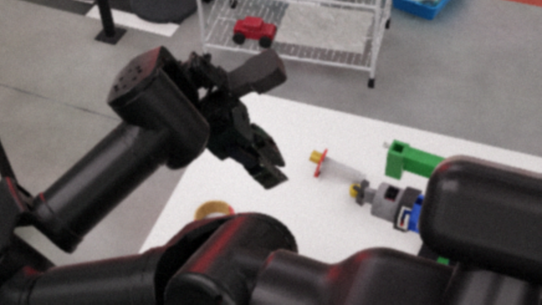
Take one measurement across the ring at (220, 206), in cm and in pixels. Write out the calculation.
Real size ≈ 6.7 cm
Opposite edges: (195, 211), (231, 205)
Size in the image = √((231 − 195)² + (211 − 205)²) = 36 px
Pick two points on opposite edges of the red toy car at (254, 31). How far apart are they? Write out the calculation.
Real size ≈ 15.5 cm
Opposite edges: (233, 28), (275, 34)
Size in the image = √((275 − 233)² + (34 − 28)²) = 42 px
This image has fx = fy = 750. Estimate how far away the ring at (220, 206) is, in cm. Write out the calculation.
Depth = focal length × real size ÷ size in the image = 750 × 6.7 ÷ 36 = 139.6 cm
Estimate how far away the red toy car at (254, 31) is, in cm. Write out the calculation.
Depth = focal length × real size ÷ size in the image = 750 × 15.5 ÷ 42 = 276.8 cm
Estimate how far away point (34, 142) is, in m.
2.689
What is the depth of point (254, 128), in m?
1.135
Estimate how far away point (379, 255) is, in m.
0.642
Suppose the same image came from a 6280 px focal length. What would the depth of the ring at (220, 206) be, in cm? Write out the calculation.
Depth = focal length × real size ÷ size in the image = 6280 × 6.7 ÷ 36 = 1168.8 cm
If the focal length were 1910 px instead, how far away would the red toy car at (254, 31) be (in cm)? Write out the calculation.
Depth = focal length × real size ÷ size in the image = 1910 × 15.5 ÷ 42 = 704.9 cm
